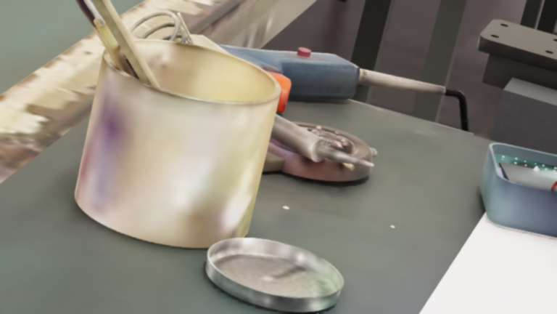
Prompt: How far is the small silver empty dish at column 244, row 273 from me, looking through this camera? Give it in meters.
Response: About 0.937 m

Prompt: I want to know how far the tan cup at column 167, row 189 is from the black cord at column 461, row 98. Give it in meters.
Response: About 0.396 m

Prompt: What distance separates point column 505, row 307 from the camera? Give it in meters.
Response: About 0.972 m

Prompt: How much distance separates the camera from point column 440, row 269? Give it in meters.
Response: About 1.003 m

